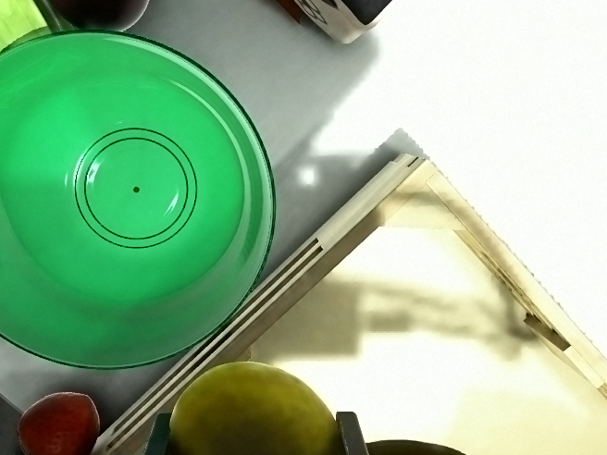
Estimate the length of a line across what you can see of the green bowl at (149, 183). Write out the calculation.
Physical span ≈ 15.3 cm
Opposite edges: (99, 29), (99, 369)
Span in pixels = 369 - 29 = 340 px
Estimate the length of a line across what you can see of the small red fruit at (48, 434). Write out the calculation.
Physical span ≈ 4.6 cm
Opposite edges: (20, 444), (98, 418)
Span in pixels = √((98 - 20)² + (444 - 418)²) = 82 px
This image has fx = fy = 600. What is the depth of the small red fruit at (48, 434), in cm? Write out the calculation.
Distance from the camera = focal length · physical span / span in pixels = 600 · 4.6 / 82 = 33.7 cm
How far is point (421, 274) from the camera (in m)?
0.352
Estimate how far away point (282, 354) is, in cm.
36.5
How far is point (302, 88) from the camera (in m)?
0.328
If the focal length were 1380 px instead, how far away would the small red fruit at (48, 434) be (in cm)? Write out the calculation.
Distance from the camera = focal length · physical span / span in pixels = 1380 · 4.6 / 82 = 77.4 cm
